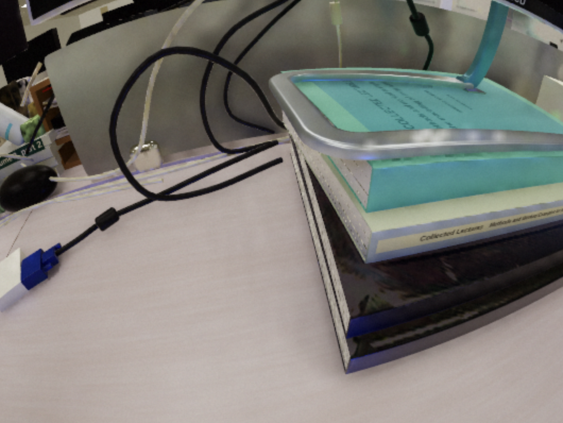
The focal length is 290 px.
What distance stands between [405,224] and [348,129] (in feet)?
0.19

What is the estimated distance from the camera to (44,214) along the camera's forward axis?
0.950 ft

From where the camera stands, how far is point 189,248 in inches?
8.80

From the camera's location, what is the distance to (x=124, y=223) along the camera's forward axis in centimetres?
25.5

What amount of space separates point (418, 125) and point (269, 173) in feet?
0.56

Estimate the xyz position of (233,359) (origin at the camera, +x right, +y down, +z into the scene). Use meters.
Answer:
(-0.029, 0.084, 0.151)

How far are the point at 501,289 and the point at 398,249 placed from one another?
83 millimetres

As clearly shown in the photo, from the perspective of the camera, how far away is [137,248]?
0.23m

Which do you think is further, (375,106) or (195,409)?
(375,106)

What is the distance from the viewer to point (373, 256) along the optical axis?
135mm

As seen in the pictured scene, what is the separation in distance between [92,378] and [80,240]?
5.47 inches

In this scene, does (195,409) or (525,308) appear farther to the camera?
(525,308)

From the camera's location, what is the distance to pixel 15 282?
18.6 cm

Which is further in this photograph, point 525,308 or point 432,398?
point 525,308

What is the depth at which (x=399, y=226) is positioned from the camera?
125 mm

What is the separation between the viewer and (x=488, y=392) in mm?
114

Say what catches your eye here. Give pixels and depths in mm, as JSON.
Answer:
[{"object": "white book", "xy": [407, 224], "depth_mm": 125}, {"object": "turquoise book", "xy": [488, 175], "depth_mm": 131}, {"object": "black book", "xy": [403, 292], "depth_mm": 123}]

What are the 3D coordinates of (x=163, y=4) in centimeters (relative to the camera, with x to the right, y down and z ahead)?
(-27.2, -47.3, 51.7)
